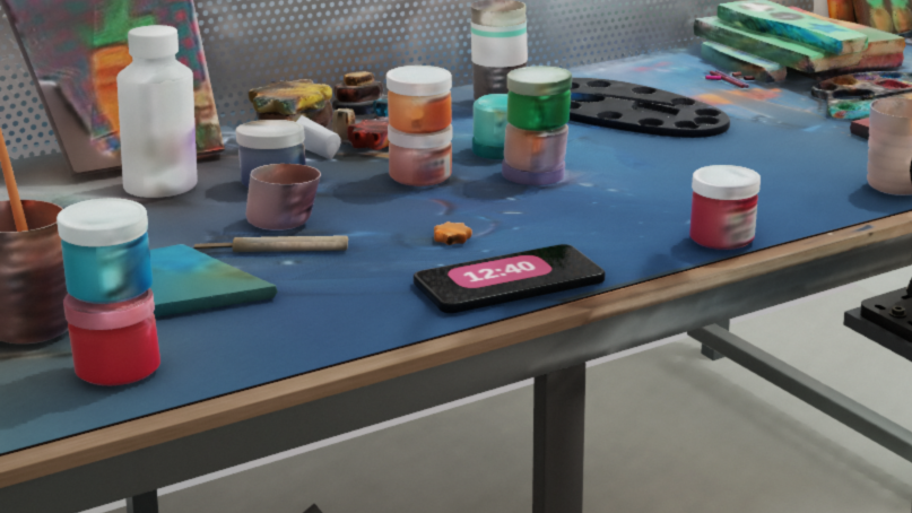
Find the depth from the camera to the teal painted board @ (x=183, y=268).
4.1 feet
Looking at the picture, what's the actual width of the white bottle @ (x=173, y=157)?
0.2 feet
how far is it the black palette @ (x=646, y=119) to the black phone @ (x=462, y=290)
1.6 feet
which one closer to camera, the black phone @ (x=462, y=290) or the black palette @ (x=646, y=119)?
the black phone
